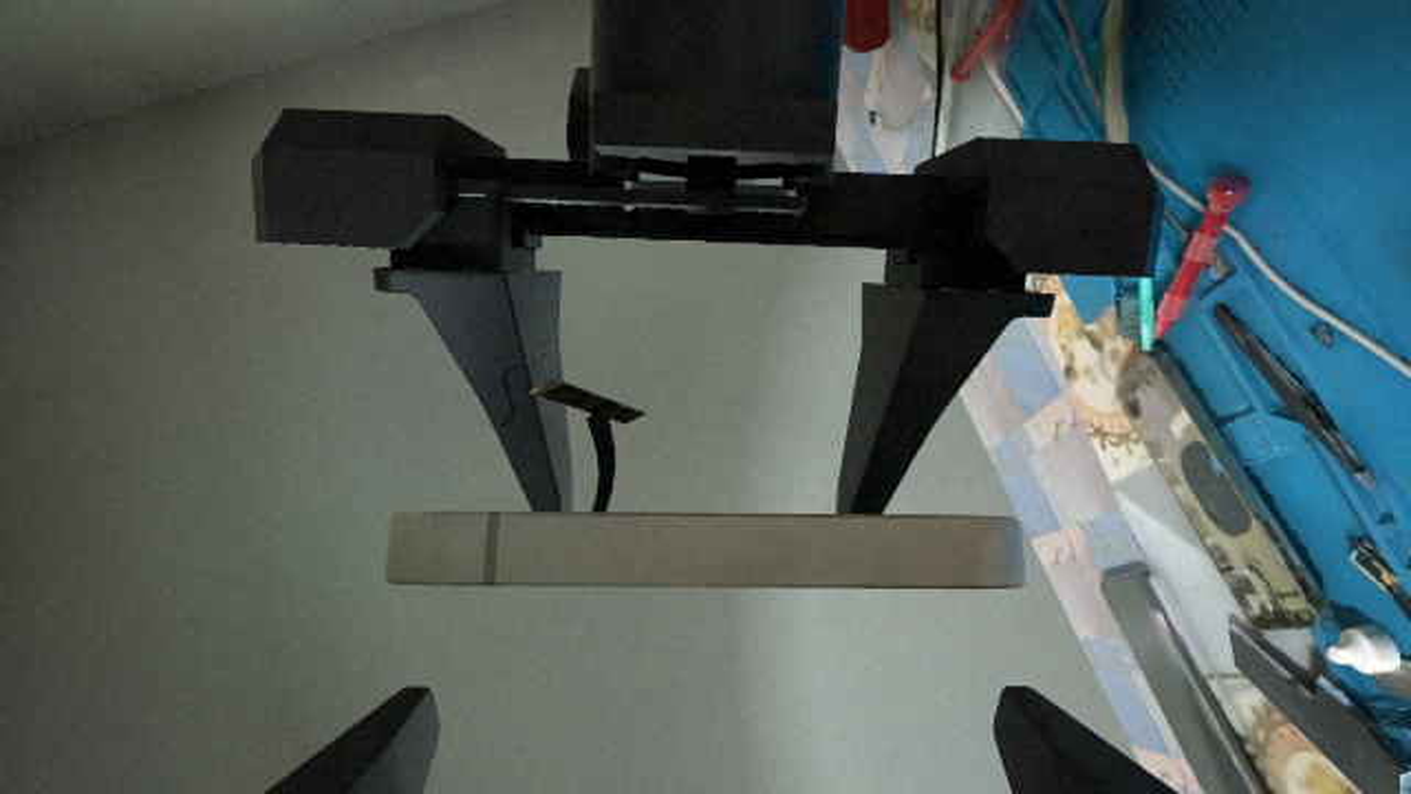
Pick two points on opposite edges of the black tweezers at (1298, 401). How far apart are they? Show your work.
True span ≈ 10.2 cm
Endpoints: (1215, 304), (1373, 489)
Span in the image = √((1373 − 1215)² + (489 − 304)²) = 243 px
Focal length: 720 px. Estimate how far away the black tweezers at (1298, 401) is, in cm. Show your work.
Depth = focal length × true span ÷ span in the image = 720 × 10.2 ÷ 243 = 30.2 cm
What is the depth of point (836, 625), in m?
1.552
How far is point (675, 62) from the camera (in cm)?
14.0
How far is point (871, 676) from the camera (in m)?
1.516
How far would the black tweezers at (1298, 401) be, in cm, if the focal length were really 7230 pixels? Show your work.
Depth = focal length × true span ÷ span in the image = 7230 × 10.2 ÷ 243 = 303.5 cm
